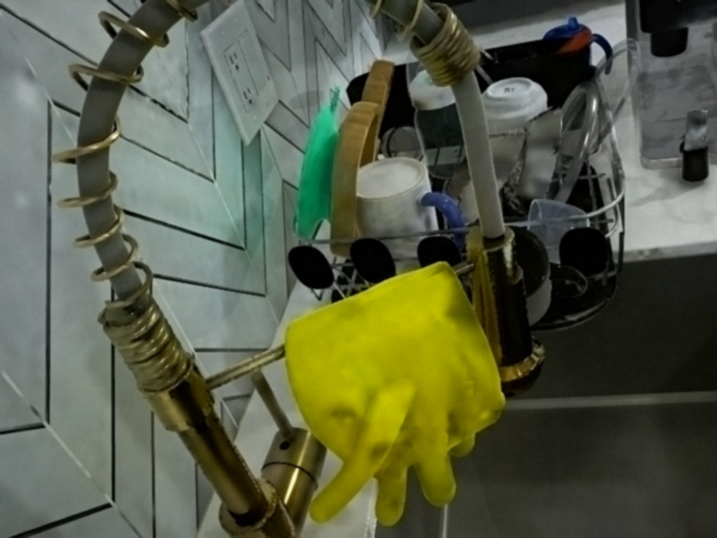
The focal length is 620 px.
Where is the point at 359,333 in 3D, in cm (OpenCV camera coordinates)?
(0.1, 3.7, 35.2)

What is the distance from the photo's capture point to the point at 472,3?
4.334 ft

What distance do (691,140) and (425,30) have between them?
533mm

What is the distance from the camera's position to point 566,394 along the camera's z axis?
0.803 meters

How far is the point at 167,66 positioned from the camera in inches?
21.67

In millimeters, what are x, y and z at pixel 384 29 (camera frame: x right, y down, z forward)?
(61, -571, 1470)

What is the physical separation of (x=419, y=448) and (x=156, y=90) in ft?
1.213

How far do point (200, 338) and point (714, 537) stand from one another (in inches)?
22.01

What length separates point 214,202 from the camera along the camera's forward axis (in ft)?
1.983

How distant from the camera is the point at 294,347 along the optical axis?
34.8 cm

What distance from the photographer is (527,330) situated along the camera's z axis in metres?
0.408

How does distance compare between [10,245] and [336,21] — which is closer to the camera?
[10,245]

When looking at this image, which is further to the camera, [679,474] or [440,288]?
[679,474]

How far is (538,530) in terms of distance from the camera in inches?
27.25

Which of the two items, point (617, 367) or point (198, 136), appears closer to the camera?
point (198, 136)

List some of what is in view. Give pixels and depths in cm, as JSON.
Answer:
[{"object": "wooden plate", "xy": [355, 139], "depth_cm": 55.8}, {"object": "yellow rubber glove", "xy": [430, 345], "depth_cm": 35.9}, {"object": "faucet", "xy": [158, 382], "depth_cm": 32.6}]

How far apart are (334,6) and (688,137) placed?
2.128 ft

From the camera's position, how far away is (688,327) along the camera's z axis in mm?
708
